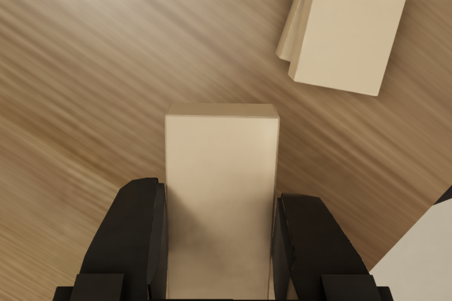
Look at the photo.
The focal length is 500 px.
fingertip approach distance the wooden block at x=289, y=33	64 millimetres
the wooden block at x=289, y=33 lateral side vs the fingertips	Right
